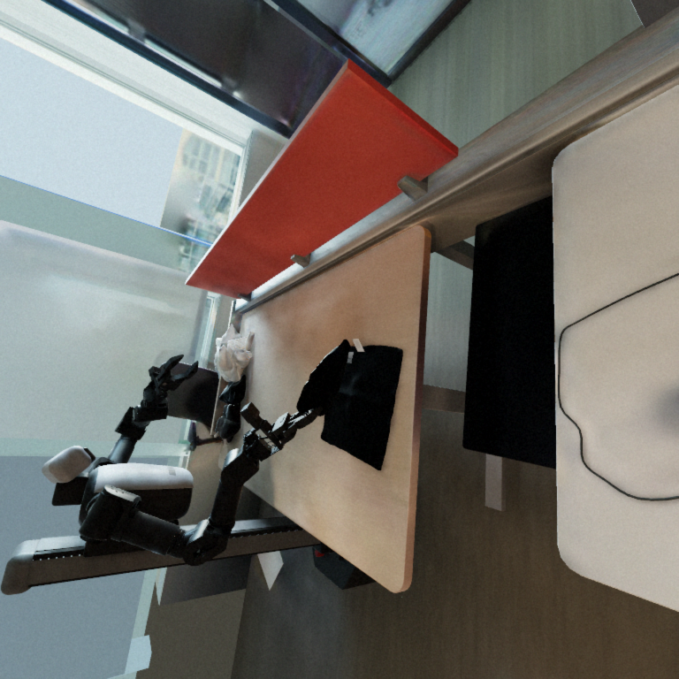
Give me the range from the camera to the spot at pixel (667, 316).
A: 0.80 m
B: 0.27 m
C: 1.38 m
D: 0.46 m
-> D
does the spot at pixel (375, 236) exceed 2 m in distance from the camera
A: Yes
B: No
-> B
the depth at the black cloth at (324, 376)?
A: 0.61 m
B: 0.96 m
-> B
